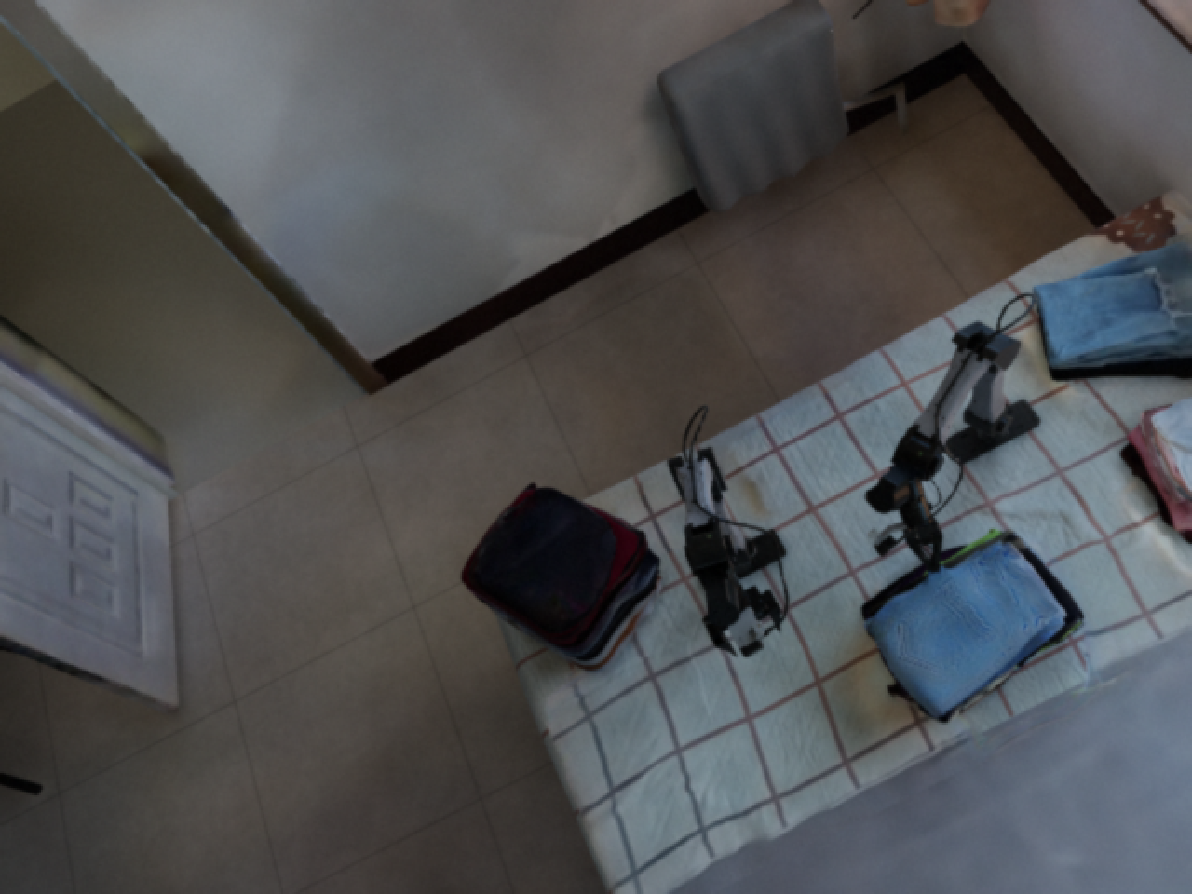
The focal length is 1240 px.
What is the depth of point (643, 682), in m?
2.70
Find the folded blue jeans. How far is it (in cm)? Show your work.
Location: (961, 604)
Edge pixels: (892, 674), (1037, 573)
Size in the image = √((1037 - 892)² + (674 - 573)²) = 177 px
Real size ≈ 34.0 cm
Depth = focal length × real size / size in the image = 1240 × 34.0 / 177 = 238.2 cm
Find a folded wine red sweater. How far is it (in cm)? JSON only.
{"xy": [626, 554], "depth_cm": 254.0}
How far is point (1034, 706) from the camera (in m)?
2.44
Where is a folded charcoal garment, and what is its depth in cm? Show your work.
Location: (537, 576)
Edge pixels: (515, 612), (581, 503)
Size in the image = √((581 - 515)² + (612 - 503)²) = 127 px
Real size ≈ 26.4 cm
Depth = focal length × real size / size in the image = 1240 × 26.4 / 127 = 257.8 cm
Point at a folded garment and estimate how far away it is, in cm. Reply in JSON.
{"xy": [628, 587], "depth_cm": 261.2}
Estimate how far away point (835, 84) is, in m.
3.40
